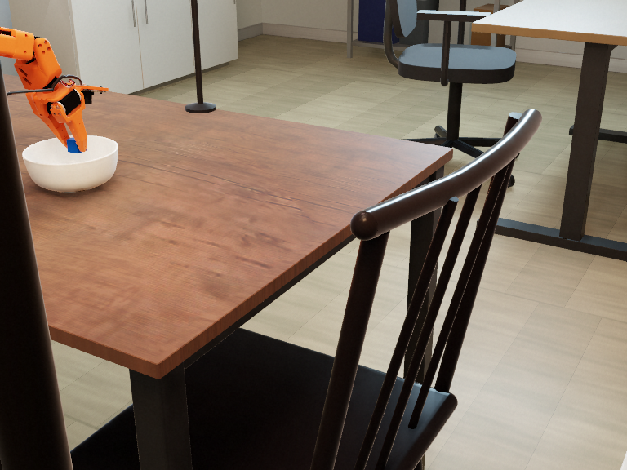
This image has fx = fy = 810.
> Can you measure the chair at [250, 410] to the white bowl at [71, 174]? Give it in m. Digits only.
0.42
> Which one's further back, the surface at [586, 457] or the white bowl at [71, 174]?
surface at [586, 457]
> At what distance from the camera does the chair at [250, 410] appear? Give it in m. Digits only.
1.18
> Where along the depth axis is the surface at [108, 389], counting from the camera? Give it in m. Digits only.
2.01
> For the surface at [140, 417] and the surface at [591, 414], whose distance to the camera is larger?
surface at [591, 414]
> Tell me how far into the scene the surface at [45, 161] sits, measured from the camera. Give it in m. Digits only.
1.22
